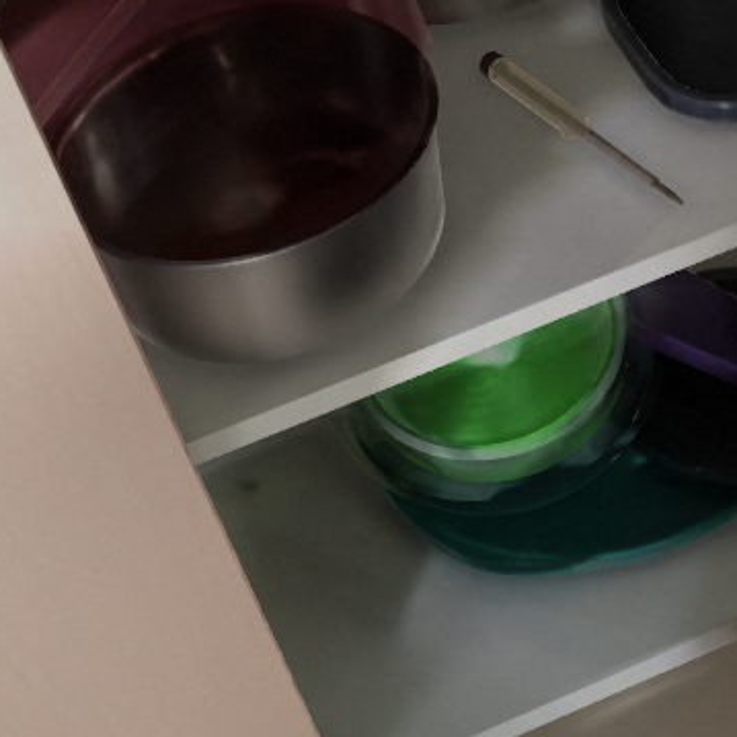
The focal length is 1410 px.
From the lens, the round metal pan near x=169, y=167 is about 650mm away.
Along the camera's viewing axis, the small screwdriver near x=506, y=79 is 641mm out.
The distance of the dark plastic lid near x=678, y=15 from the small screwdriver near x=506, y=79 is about 92mm.
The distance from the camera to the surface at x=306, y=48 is 624mm.
